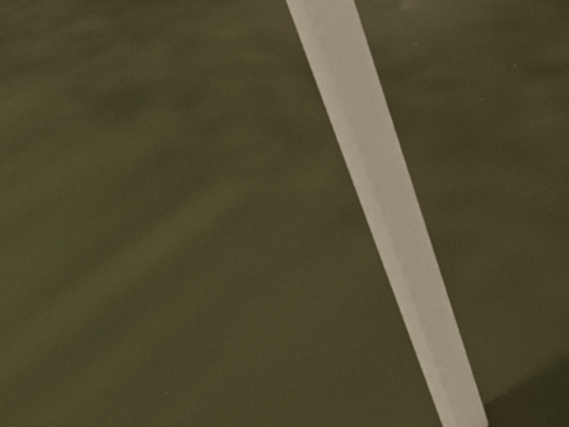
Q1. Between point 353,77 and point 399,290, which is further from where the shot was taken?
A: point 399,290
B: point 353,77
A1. A: point 399,290

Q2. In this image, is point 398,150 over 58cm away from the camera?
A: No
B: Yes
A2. A: No

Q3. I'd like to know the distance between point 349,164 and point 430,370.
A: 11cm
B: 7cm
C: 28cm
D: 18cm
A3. A: 11cm

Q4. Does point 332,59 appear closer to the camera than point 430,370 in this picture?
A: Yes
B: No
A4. A: Yes

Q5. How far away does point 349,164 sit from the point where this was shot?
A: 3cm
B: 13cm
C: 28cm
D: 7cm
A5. C: 28cm

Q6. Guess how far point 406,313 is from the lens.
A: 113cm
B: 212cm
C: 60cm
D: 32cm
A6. D: 32cm

